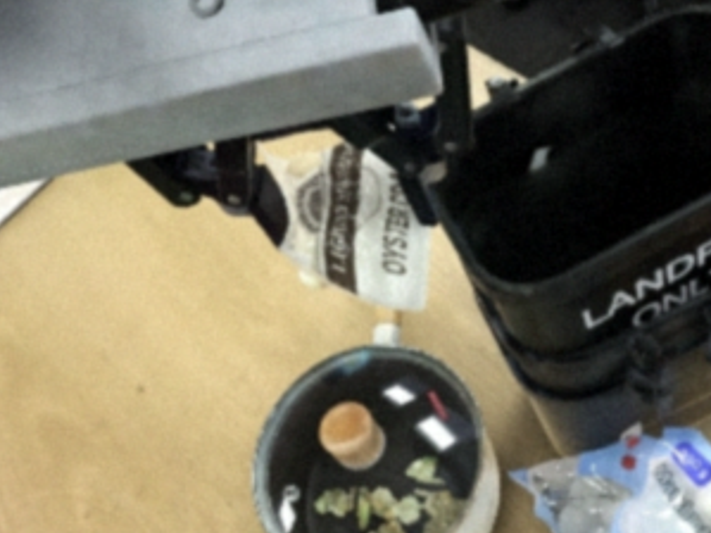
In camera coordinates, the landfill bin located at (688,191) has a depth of 0.532 m.
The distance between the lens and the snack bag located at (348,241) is 0.330 m.
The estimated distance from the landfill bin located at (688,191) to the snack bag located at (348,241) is 0.307 m.
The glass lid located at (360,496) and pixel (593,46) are 0.315 m apart.
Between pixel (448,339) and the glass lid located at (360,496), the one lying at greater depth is pixel (448,339).
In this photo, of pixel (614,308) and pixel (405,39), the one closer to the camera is pixel (405,39).
